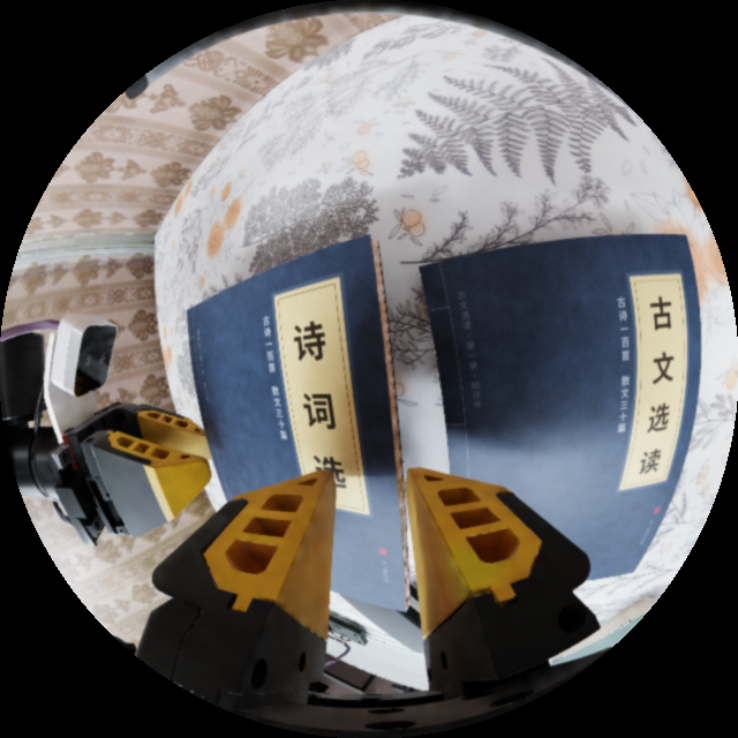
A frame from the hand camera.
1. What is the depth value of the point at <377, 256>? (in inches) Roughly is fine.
I'd estimate 3 inches.
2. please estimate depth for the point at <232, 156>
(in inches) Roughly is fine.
Around 7 inches.
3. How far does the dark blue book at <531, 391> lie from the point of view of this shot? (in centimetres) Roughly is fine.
Estimated at 8 centimetres.
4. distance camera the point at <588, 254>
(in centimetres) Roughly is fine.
6 centimetres, roughly.
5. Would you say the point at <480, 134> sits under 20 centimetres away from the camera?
yes
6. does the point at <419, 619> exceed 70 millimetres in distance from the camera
yes
